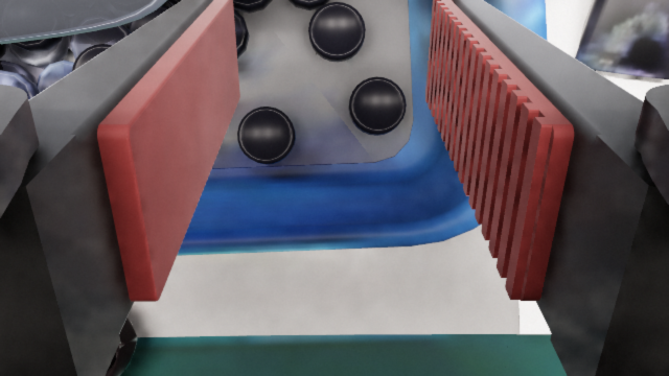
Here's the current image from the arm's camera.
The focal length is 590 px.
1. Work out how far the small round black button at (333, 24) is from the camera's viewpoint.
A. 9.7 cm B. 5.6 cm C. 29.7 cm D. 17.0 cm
D. 17.0 cm
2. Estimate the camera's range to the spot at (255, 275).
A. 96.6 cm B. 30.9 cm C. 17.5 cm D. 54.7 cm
C. 17.5 cm
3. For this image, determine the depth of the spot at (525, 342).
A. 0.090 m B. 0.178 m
B. 0.178 m
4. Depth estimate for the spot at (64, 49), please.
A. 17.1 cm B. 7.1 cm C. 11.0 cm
A. 17.1 cm
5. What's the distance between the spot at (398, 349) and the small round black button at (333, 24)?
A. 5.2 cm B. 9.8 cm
B. 9.8 cm
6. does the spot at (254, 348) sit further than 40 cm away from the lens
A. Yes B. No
B. No
